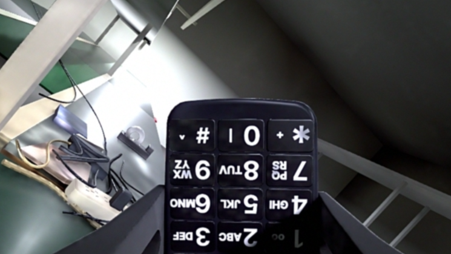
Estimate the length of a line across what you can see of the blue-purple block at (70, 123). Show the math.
Actual size ≈ 10.3 cm
Edges: (55, 111), (87, 136)
Size in pixels = sqrt((87 - 55)^2 + (136 - 111)^2) = 41 px
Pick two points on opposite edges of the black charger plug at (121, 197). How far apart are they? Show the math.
Actual size ≈ 3.7 cm
Edges: (113, 207), (128, 190)
Size in pixels = sqrt((128 - 113)^2 + (207 - 190)^2) = 23 px
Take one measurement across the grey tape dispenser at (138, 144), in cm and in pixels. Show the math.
Actual size ≈ 12.1 cm
Edges: (121, 131), (150, 154)
Size in pixels = sqrt((150 - 121)^2 + (154 - 131)^2) = 37 px
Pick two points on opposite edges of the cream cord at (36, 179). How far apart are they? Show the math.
Actual size ≈ 10.4 cm
Edges: (3, 159), (67, 197)
Size in pixels = sqrt((67 - 3)^2 + (197 - 159)^2) = 74 px
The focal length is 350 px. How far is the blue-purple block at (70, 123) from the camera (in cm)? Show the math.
Distance = focal length * actual size / size in pixels = 350 * 10.3 / 41 = 87.9 cm
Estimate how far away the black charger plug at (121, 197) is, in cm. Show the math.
Distance = focal length * actual size / size in pixels = 350 * 3.7 / 23 = 56.3 cm
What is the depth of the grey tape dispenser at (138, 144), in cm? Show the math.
Distance = focal length * actual size / size in pixels = 350 * 12.1 / 37 = 114.5 cm
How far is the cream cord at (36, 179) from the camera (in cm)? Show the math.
Distance = focal length * actual size / size in pixels = 350 * 10.4 / 74 = 49.2 cm
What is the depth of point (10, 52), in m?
1.095
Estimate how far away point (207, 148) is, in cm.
10.5
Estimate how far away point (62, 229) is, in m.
0.485
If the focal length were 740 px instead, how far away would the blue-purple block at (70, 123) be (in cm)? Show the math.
Distance = focal length * actual size / size in pixels = 740 * 10.3 / 41 = 185.9 cm
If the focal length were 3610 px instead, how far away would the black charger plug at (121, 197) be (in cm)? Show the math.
Distance = focal length * actual size / size in pixels = 3610 * 3.7 / 23 = 580.7 cm
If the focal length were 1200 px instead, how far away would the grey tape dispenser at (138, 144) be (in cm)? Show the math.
Distance = focal length * actual size / size in pixels = 1200 * 12.1 / 37 = 392.4 cm
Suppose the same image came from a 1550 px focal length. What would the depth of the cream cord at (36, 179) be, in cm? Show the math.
Distance = focal length * actual size / size in pixels = 1550 * 10.4 / 74 = 217.8 cm
